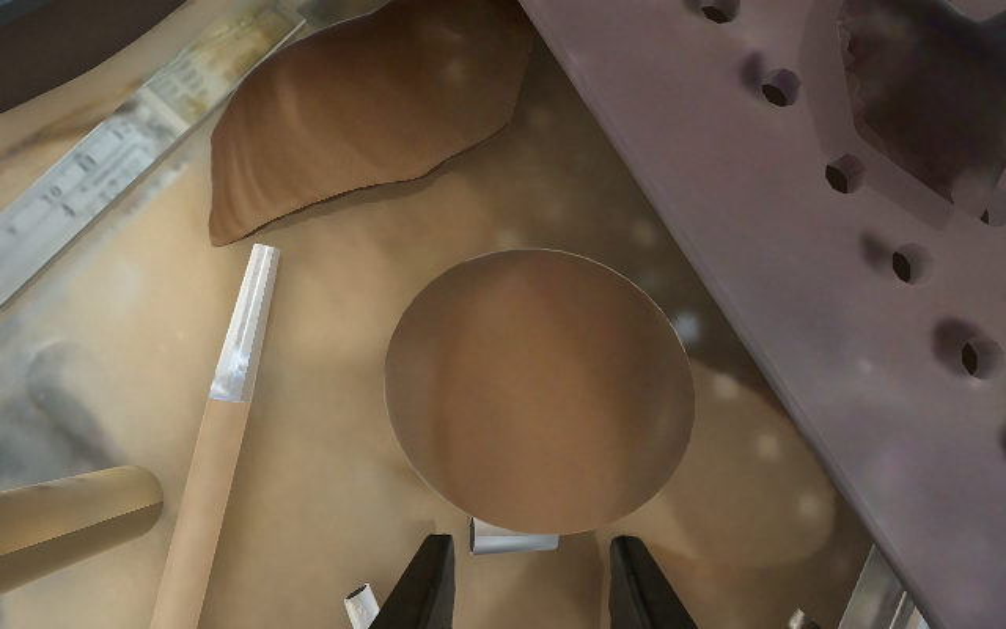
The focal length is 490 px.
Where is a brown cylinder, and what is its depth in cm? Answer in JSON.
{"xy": [524, 367], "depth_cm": 6.7}
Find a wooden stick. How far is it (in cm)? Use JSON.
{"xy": [252, 312], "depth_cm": 10.8}
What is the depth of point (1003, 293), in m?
0.07
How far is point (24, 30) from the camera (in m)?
0.11
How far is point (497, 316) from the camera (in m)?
0.07
